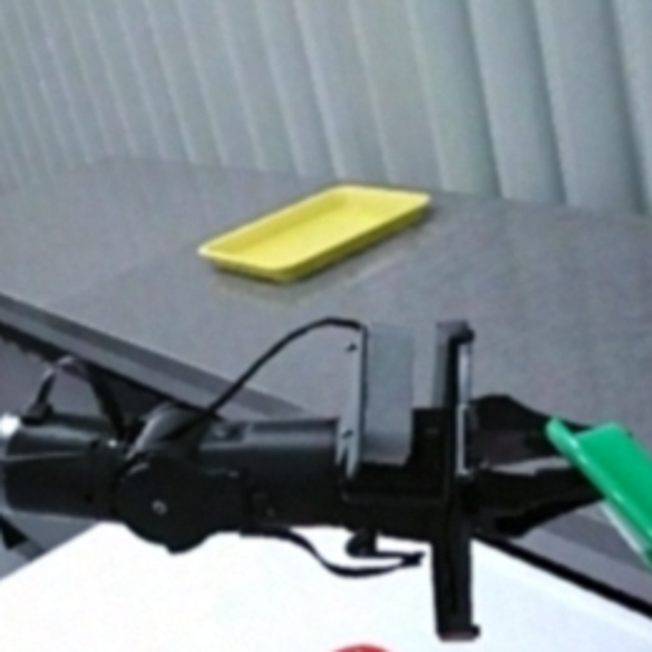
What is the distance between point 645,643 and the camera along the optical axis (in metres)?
0.96

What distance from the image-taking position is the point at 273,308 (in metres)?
1.62

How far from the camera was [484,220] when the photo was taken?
1753 millimetres

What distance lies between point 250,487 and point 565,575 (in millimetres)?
603

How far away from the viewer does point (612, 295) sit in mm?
1379

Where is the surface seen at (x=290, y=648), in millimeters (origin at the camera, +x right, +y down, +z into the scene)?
(-32, 296, 1066)

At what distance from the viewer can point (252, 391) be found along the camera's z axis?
1.39 m

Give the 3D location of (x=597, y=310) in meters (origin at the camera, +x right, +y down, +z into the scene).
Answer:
(0.317, -0.018, 1.350)

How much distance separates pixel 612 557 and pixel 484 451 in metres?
0.44

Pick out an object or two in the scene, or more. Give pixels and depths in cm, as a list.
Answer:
- yellow tray [343, 227]: 188.0 cm

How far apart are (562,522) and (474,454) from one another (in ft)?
1.47

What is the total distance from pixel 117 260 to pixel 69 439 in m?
1.46

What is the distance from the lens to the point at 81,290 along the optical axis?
6.286ft

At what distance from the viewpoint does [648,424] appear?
1.09 m

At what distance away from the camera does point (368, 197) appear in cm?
193.9
